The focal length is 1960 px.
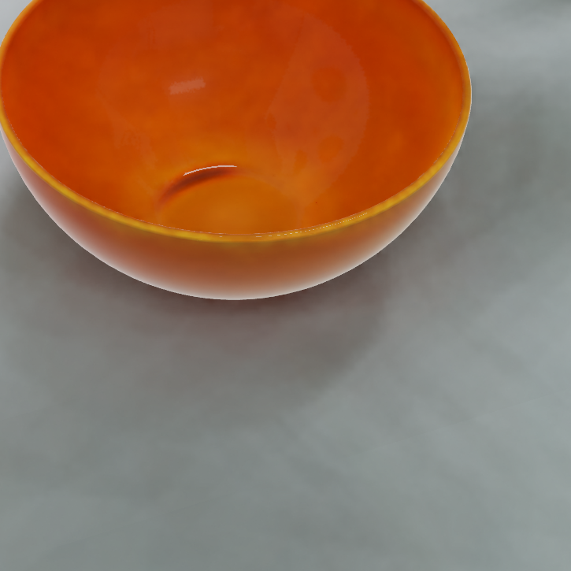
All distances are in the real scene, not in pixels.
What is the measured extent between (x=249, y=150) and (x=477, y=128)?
0.07 metres

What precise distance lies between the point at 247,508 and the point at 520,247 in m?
0.11

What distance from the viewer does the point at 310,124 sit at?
1.708ft

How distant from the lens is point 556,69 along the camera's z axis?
22.21 inches

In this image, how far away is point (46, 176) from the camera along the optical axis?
445 mm

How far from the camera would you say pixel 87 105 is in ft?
1.67

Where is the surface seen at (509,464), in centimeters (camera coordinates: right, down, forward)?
(5.3, 4.2, 46.0)

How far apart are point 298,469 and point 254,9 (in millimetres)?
134

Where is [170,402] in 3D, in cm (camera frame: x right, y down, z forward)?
(-2.7, 2.8, 46.9)

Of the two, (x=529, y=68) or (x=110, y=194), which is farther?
(x=529, y=68)

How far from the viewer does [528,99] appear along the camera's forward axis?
0.55m

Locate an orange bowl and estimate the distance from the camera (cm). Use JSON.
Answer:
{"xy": [258, 194], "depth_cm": 51.4}

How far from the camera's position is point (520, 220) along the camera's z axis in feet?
1.70

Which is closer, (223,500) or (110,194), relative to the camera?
(223,500)

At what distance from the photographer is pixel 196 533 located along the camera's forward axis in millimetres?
441

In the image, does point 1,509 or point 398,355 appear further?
point 398,355

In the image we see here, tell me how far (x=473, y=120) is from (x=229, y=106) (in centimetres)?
7.1

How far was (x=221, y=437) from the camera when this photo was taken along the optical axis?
18.18 inches
